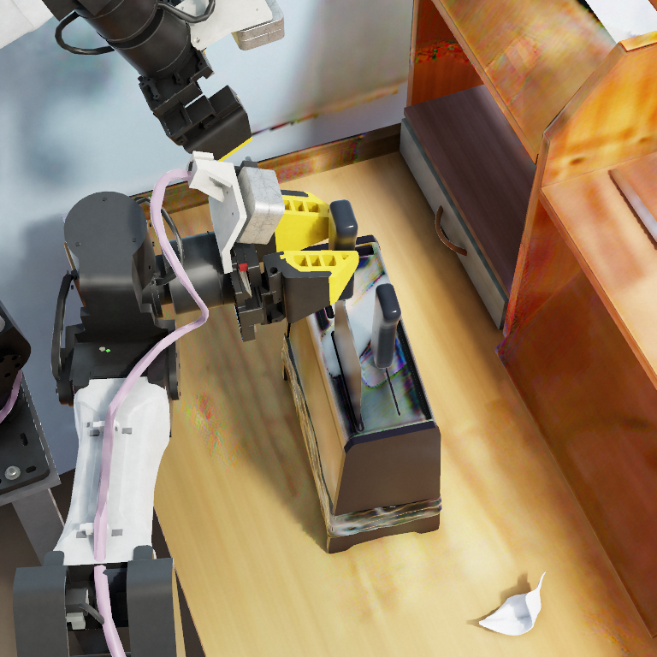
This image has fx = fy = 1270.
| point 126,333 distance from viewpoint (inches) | 36.4 |
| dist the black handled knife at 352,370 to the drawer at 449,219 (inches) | 16.2 |
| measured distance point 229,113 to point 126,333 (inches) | 9.0 |
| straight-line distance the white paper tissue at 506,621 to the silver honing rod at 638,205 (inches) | 15.7 |
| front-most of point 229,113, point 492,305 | point 229,113 |
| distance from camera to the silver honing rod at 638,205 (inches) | 43.5 |
